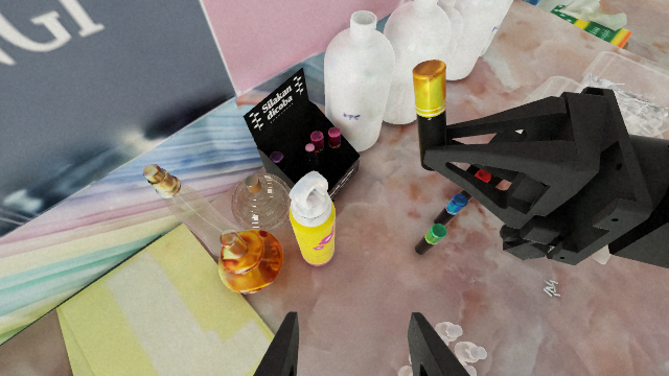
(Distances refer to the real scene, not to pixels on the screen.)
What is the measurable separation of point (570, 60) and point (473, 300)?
59.7 cm

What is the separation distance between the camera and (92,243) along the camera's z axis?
336mm

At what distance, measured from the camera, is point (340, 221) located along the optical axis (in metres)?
0.424

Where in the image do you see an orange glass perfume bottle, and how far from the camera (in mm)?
(238,268), 303 mm

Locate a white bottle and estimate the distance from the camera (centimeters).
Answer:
[346,109], 39.5 centimeters

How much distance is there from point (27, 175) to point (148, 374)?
249 mm

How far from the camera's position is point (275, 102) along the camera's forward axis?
0.352m

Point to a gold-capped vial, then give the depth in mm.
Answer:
(431,108), 169 mm

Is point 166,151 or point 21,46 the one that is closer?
point 21,46

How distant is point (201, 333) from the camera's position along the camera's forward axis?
0.346 meters

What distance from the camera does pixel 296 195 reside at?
0.748 feet

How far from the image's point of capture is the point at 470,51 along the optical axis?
51.6 centimetres

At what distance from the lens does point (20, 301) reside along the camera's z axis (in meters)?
0.320

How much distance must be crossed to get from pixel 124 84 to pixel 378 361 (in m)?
0.397

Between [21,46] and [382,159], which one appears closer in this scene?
[21,46]

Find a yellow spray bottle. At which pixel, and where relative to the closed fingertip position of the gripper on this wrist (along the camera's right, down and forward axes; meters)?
(321, 236), offset (-0.020, 0.001, 0.182)

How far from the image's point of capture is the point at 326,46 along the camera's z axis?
0.383 meters

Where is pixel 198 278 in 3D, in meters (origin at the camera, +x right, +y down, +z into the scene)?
(-0.186, 0.123, 0.378)

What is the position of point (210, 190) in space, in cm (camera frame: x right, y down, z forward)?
(-18.7, 0.4, 42.0)

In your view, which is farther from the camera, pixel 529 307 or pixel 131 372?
pixel 529 307

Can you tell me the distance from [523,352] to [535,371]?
0.021 meters

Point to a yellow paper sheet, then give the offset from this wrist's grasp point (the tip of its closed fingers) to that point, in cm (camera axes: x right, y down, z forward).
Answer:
[74, 348], offset (-32.5, 14.7, 23.8)
